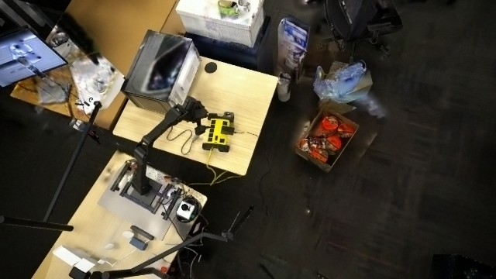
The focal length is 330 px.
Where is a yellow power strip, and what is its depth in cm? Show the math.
Location: (222, 140)
Edges: (215, 148), (220, 116)
Apparent size = √((220 − 215)² + (148 − 116)²) = 32 px
Physical size ≈ 20.3 cm
Depth = focal length × physical size / apparent size = 330 × 20.3 / 32 = 209.3 cm
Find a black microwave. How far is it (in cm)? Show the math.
Location: (167, 56)
Edges: (146, 109), (174, 35)
Apparent size = √((174 − 146)² + (109 − 35)²) = 79 px
Physical size ≈ 48.9 cm
Depth = focal length × physical size / apparent size = 330 × 48.9 / 79 = 204.3 cm
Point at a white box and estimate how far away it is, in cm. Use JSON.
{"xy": [212, 29], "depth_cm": 222.7}
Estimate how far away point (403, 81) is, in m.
2.929
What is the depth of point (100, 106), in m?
1.855
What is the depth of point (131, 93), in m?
1.872
